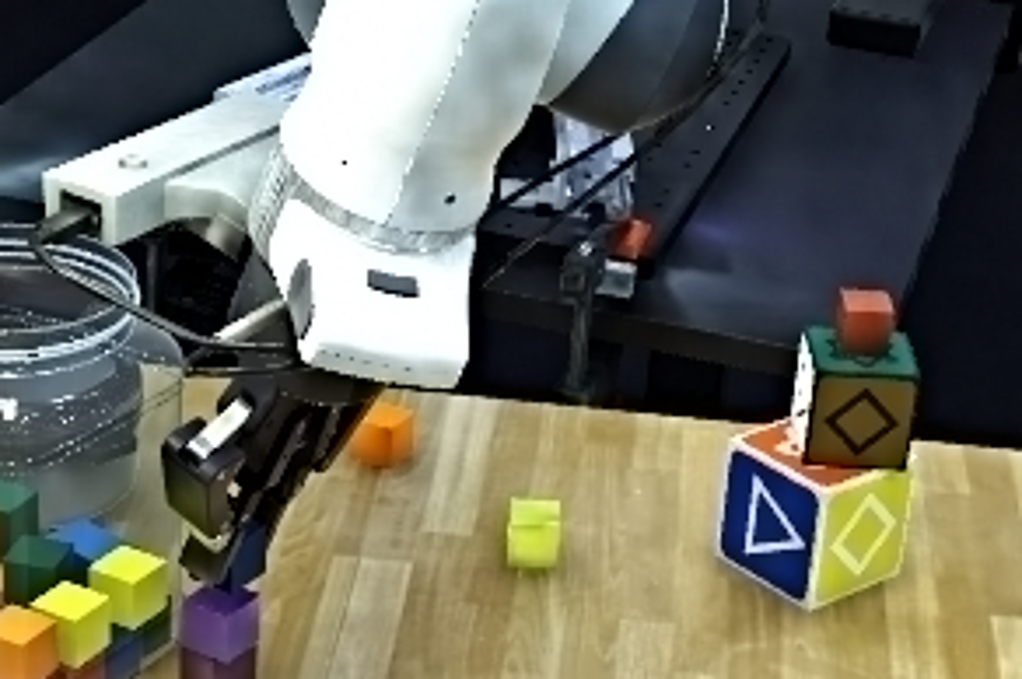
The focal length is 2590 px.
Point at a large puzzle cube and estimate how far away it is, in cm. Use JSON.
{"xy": [775, 526], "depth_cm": 131.5}
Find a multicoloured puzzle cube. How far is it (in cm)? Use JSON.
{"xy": [869, 428], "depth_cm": 129.6}
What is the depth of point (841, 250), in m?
1.63
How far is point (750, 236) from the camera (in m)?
1.63
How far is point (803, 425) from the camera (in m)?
1.31
